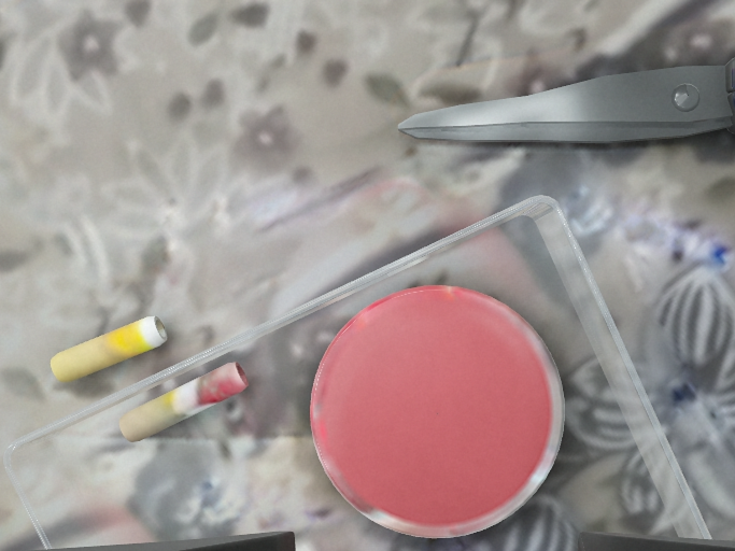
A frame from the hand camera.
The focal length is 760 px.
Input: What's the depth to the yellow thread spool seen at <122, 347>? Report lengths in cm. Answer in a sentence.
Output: From where the picture was taken, the yellow thread spool seen at <122, 347> is about 14.2 cm away.
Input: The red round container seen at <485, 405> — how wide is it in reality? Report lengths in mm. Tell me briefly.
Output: The red round container seen at <485, 405> measures 47 mm across.
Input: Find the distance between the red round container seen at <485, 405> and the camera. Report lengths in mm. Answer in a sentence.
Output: The depth of the red round container seen at <485, 405> is 141 mm.
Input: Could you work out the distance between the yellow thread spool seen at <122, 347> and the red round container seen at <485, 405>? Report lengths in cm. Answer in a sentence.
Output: The Euclidean distance from the yellow thread spool seen at <122, 347> to the red round container seen at <485, 405> measures 6.9 cm.
